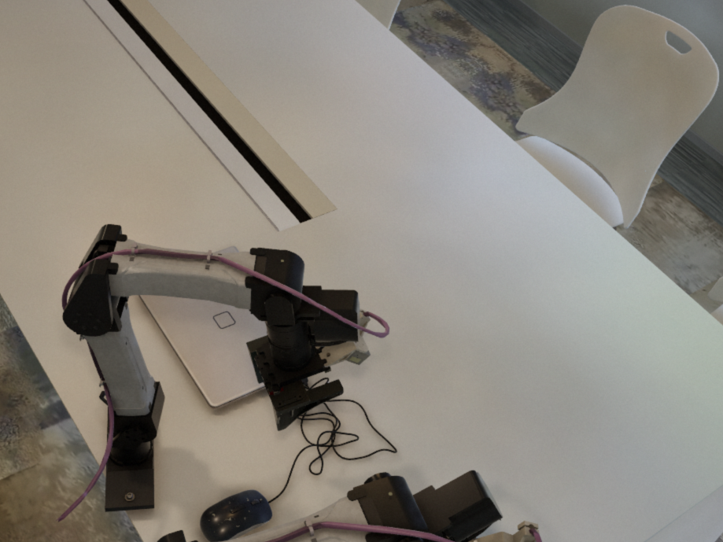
Input: Is the distance from the camera to pixel x=51, y=396 smaller than the distance from the camera to the black computer mouse @ x=243, y=512? True or false?
Output: False
Input: How far away does the black cord @ x=332, y=435 sit from the point where this was shot?
Output: ~161 cm
Input: In terms of distance from the camera, by what margin does pixel x=283, y=164 exceed pixel x=247, y=325?
Output: ~36 cm
